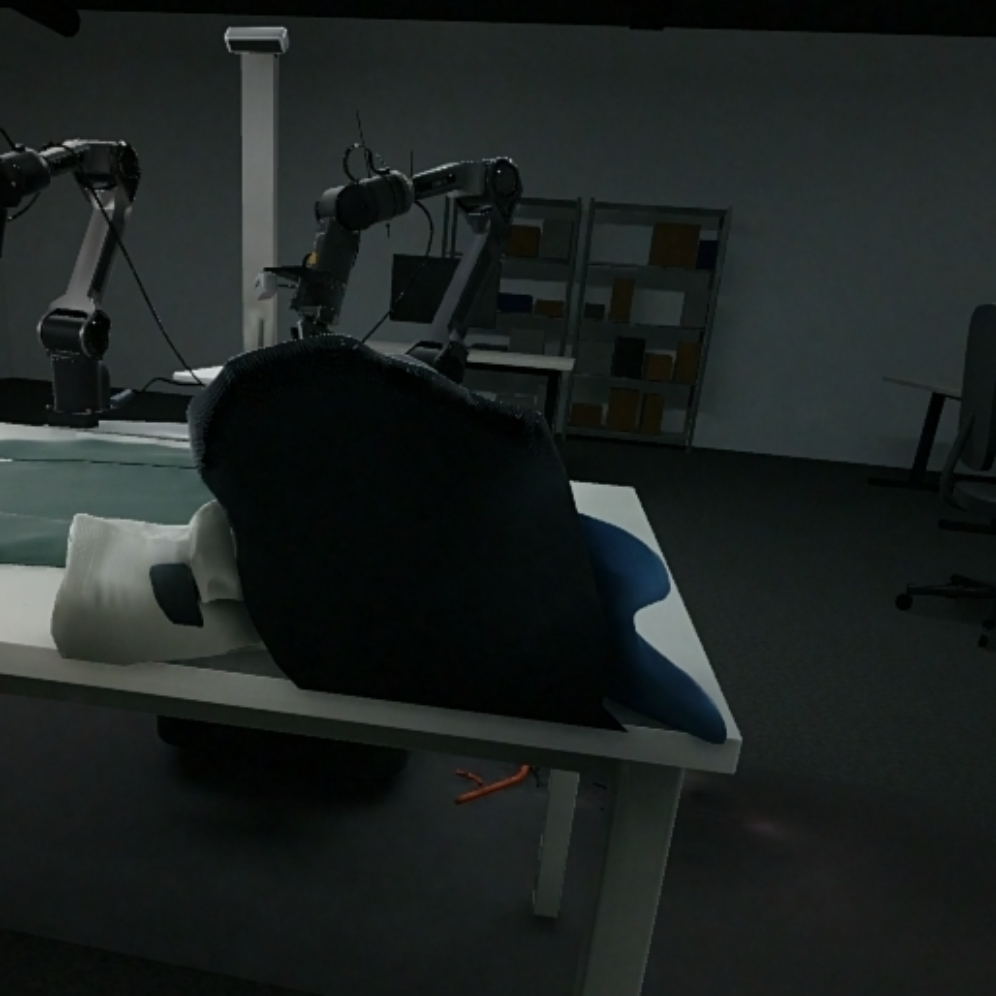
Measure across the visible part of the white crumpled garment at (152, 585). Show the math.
Actual size ~ 9.8 cm
Endpoints: (147, 523), (160, 660)
Apparent size = sqrt((160 - 147)**2 + (660 - 523)**2) = 138 px
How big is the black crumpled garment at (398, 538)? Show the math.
Actual size ~ 23.1 cm
Endpoints: (345, 335), (442, 707)
Apparent size = sqrt((442 - 345)**2 + (707 - 335)**2) = 384 px
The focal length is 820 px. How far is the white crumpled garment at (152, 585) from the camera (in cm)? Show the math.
Distance = focal length * actual size / apparent size = 820 * 9.8 / 138 = 58.2 cm
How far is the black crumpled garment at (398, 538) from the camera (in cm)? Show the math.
Distance = focal length * actual size / apparent size = 820 * 23.1 / 384 = 49.3 cm
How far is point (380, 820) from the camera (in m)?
1.644
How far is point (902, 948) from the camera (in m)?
1.412
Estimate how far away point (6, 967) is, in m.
1.229
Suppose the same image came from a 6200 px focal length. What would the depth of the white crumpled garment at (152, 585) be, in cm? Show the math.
Distance = focal length * actual size / apparent size = 6200 * 9.8 / 138 = 440.3 cm
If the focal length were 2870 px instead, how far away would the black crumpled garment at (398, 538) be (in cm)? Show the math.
Distance = focal length * actual size / apparent size = 2870 * 23.1 / 384 = 172.6 cm
